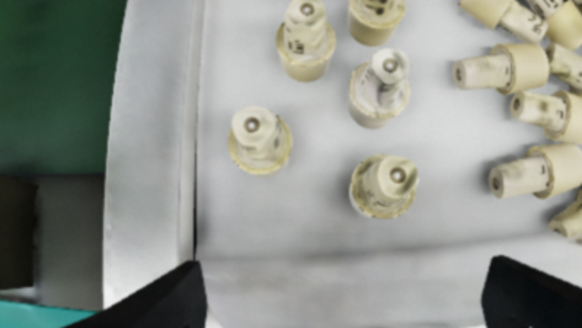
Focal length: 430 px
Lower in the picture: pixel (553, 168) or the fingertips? the fingertips
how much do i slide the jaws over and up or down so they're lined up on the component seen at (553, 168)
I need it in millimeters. 83 to the right, then 1 up
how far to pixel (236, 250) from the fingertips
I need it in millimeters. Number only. 70
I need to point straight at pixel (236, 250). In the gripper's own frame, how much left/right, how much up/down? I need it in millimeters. 36 to the left, then 29 down
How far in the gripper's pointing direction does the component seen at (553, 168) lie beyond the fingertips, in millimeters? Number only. 56
